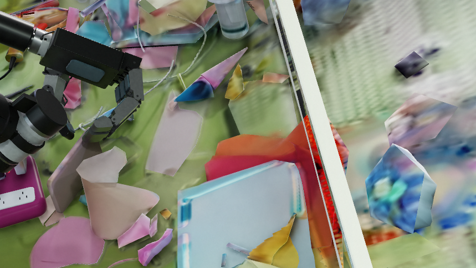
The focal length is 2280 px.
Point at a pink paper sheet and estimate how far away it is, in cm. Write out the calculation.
Pixel: (66, 247)
Opposite edges: (32, 249), (97, 236)
Span in the image = sqrt((97 - 32)**2 + (249 - 236)**2) = 66 px
Real span ~ 11.1 cm
Depth = focal length * real span / span in the image = 2280 * 11.1 / 66 = 383.5 cm
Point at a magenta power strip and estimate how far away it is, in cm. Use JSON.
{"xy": [29, 197], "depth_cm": 383.0}
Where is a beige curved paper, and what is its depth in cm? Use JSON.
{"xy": [102, 191], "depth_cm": 374.2}
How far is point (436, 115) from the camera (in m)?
3.790
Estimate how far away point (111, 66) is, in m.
3.774
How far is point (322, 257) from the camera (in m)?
3.600
